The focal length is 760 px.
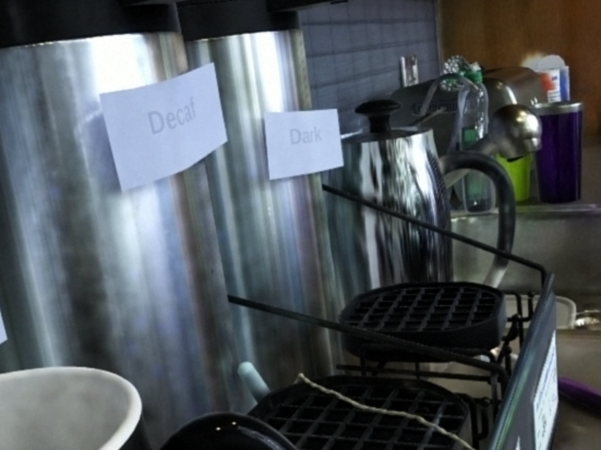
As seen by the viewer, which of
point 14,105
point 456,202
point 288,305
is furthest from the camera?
point 456,202

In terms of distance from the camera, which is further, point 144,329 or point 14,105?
point 144,329

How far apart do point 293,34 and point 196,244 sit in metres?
0.201

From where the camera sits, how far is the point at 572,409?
0.570 metres

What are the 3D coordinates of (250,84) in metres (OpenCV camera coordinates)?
(-0.032, -0.088, 0.476)

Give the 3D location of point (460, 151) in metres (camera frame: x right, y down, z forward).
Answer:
(0.134, -0.061, 0.641)

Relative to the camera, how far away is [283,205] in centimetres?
49.9

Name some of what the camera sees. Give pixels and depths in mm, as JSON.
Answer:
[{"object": "marker", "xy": [253, 380], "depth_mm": 391}, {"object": "drip tray grid", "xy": [377, 418], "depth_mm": 361}]

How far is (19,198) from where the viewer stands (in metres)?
0.312

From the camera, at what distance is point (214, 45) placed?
1.523 feet

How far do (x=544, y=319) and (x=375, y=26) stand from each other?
3.645ft

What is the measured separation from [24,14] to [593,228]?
102.4 cm

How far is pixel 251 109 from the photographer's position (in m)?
0.479

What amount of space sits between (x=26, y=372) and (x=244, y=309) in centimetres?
30.0

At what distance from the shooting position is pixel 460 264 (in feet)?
4.082

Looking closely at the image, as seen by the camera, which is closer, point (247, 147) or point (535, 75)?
point (247, 147)

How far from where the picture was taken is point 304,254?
20.31 inches

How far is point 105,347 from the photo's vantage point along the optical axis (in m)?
0.330
